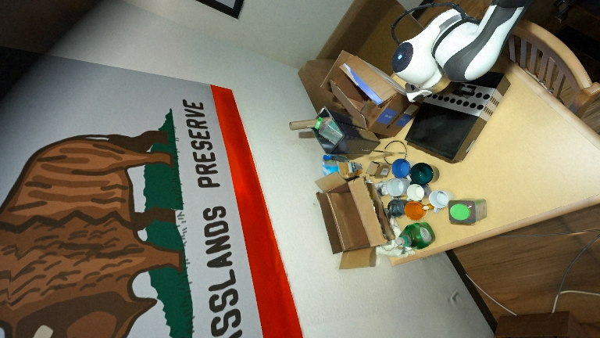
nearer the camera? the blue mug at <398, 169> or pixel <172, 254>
Closer: pixel <172, 254>

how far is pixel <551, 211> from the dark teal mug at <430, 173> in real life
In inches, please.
I get 15.9 in.

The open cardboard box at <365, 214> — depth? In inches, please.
37.8 in or so.

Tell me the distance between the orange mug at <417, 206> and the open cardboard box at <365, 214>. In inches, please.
My estimate is 13.2 in.

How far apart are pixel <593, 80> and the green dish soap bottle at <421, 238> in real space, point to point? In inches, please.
Approximately 51.4 in.

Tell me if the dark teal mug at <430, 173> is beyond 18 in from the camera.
Yes.

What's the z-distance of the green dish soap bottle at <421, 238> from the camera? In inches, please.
37.5 in.

